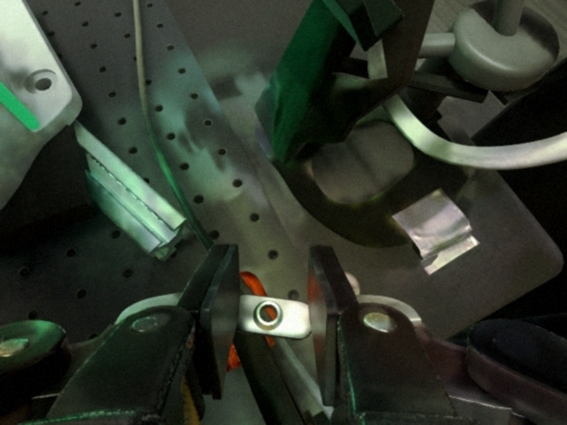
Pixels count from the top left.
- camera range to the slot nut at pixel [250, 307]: 0.099m
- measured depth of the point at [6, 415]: 0.044m
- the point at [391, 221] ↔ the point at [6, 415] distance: 0.191m
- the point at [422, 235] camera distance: 0.198m
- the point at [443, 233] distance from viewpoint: 0.199m
